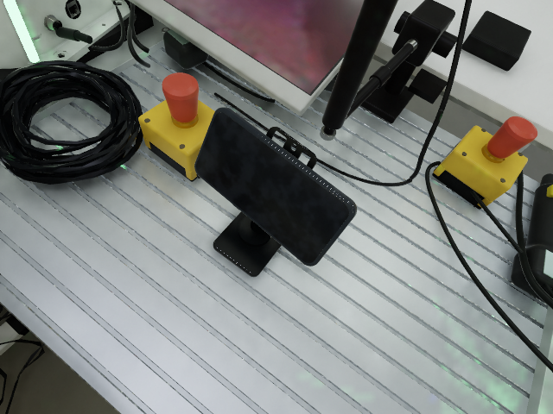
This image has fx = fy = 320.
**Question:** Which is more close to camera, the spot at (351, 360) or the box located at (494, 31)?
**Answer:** the spot at (351, 360)

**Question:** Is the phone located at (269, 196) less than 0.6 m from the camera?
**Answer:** yes

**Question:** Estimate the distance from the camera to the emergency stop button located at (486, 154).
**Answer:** approx. 0.379 m

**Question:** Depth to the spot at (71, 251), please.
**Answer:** approx. 0.315 m

